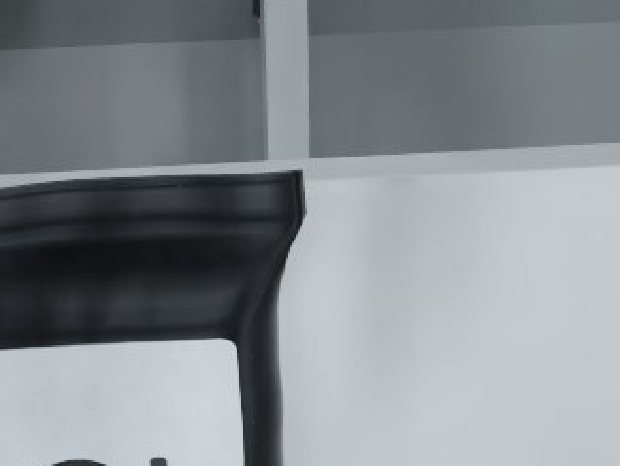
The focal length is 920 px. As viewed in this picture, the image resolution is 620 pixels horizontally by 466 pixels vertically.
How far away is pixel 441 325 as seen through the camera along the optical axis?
0.192 m

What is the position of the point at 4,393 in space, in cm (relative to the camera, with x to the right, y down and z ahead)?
(-5.1, 2.7, 15.0)

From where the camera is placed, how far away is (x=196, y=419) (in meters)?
0.156

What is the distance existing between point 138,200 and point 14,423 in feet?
0.140

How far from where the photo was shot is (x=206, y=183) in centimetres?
15.8

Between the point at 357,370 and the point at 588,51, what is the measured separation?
848 mm

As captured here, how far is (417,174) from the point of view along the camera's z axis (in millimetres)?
182

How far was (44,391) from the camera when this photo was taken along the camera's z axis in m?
0.151

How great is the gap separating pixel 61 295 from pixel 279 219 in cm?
3.9

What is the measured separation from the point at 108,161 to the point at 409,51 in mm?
322

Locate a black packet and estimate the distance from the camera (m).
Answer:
[12, 393], 0.150 m

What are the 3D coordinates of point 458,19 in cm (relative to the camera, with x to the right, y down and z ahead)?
(14.5, -21.2, 93.6)

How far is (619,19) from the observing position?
37.96 inches

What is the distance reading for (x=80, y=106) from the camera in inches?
35.29

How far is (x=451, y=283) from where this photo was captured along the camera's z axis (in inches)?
7.46
